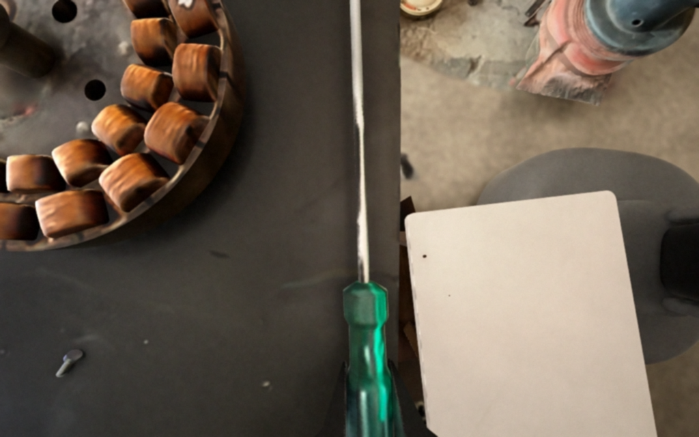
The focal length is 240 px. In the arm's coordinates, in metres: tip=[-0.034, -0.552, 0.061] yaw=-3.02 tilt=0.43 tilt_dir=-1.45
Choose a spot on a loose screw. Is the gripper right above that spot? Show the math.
Loose screw: at (74, 354)
Where the gripper would land: (364, 339)
Offset right in the image ~ -0.148 m
Offset up in the image ~ -0.006 m
Image right, in the arm's axes = (cos(yaw), sin(yaw)) = (cos(-3.02), sin(-3.02)) = (-0.993, -0.121)
Image up, in the arm's axes = (-sin(yaw), cos(yaw)) = (0.121, -0.993)
Move = offset right * image right + offset up * image up = -0.148 * (-0.993, -0.121) + (-0.006) * (0.121, -0.993) = (0.146, 0.024) m
Goal = tip + move = (-0.034, -0.552) + (0.146, 0.024) = (0.112, -0.528) m
Distance to move = sqrt(0.146**2 + 0.024**2) = 0.148 m
Lined up (within 0.02 m)? 0.148 >= 0.02, so no
